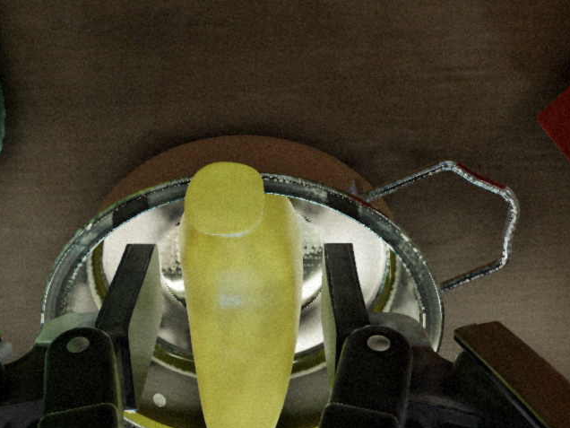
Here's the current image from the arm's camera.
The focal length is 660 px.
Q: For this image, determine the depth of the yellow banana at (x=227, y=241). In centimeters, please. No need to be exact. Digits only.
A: 14
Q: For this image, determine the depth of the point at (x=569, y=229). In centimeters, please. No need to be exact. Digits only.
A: 19
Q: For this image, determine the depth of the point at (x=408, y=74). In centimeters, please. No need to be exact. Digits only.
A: 16
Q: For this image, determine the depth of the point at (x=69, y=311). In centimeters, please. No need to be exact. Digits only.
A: 16
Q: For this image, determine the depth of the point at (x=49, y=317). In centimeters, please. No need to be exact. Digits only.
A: 16
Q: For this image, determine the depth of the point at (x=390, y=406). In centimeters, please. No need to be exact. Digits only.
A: 11
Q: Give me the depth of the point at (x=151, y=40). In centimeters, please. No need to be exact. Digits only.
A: 15
